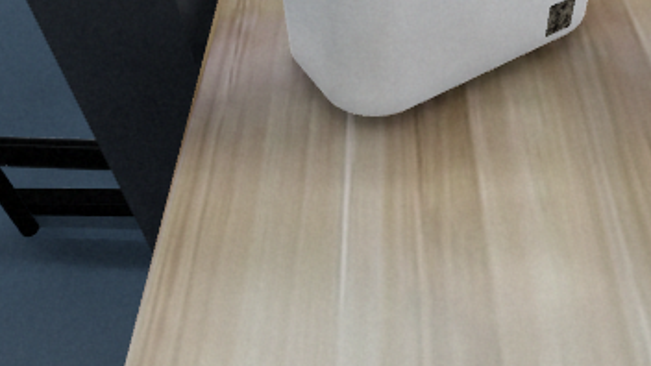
1. What's the spatial distance between the surface at [437, 100] and the surface at [19, 281]?
about 112.8cm
2. Depth of the surface at [152, 195] from the viewer?
about 81.7cm
3. Please tell me the depth of the surface at [280, 84] as seen from the camera.
about 53.1cm
4. The surface at [228, 300] — depth?
about 41.2cm
5. Check if the surface at [19, 281] is closer to camera than the surface at [576, 91]. Write 1 for yes and 0 for no.
0
6. Need depth of the surface at [437, 100] from the camera.
about 50.2cm
7. From this vantage point, how far off is the surface at [631, 132]?
about 46.6cm
